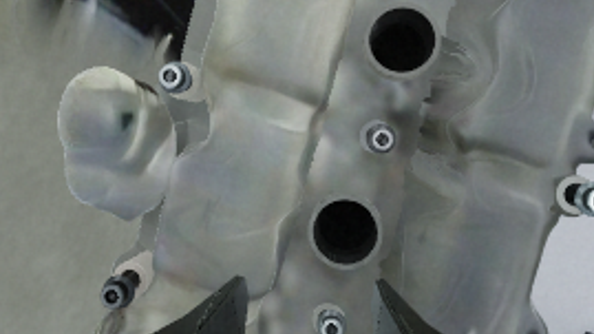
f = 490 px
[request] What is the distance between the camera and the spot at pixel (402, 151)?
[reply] Roughly 0.21 metres from the viewpoint.
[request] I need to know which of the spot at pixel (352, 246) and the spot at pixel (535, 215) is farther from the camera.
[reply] Looks like the spot at pixel (352, 246).
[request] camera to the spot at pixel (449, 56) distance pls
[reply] 0.20 metres, roughly.
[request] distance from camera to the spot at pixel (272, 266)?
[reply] The spot at pixel (272, 266) sits about 0.21 metres away.
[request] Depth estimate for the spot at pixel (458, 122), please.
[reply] That's 0.19 metres.
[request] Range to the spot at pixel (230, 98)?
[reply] Around 0.19 metres.
